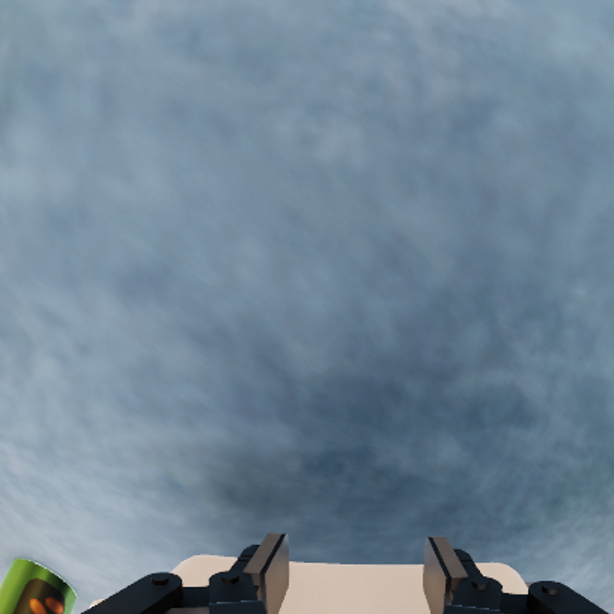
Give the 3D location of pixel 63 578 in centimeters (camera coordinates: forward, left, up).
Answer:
(26.8, 21.8, -21.1)

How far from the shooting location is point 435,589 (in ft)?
0.340

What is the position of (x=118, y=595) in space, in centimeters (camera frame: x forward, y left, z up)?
(8.0, 5.0, -6.6)

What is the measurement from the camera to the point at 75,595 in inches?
10.81

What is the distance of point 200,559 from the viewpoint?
151mm

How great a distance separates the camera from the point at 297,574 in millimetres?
142

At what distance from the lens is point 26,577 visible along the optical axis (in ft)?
0.810

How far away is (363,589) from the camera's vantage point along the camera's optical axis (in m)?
0.131

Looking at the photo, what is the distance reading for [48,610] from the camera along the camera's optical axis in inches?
9.31

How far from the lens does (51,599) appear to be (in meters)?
0.245

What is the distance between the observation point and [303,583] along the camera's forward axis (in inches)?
5.36

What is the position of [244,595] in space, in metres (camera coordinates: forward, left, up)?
(0.085, 0.017, -0.068)
